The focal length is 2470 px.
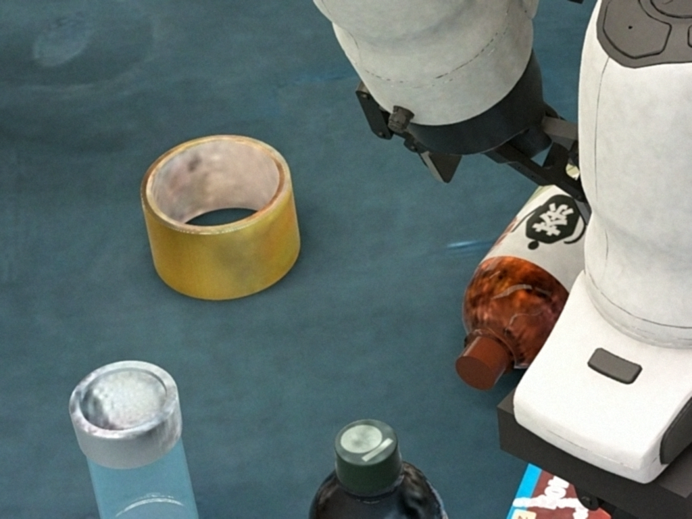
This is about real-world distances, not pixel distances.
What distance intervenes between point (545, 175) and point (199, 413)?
266 mm

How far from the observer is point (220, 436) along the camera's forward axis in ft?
4.579

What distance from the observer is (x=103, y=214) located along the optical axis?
1.548 m

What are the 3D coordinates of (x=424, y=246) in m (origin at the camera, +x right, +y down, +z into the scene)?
(0.048, -0.008, 1.497)

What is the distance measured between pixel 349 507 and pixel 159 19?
0.636 m

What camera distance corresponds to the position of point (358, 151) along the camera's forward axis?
156.9 centimetres

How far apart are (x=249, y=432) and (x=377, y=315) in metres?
0.115

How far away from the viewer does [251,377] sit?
1.428m

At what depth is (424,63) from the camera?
1.145 metres

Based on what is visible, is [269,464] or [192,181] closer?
[269,464]

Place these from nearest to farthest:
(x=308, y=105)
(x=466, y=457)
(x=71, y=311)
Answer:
(x=466, y=457), (x=71, y=311), (x=308, y=105)

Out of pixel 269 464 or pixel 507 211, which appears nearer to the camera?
pixel 269 464

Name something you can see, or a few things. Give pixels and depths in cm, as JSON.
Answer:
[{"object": "yellow tape roll", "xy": [253, 164], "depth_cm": 150.9}]

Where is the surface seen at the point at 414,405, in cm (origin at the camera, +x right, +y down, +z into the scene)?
(3.9, 8.3, 139.9)

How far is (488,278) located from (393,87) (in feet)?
0.790

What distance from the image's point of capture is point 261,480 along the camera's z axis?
1.367 metres

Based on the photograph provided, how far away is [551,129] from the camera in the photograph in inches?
49.16

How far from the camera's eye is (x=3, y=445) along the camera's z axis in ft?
4.615
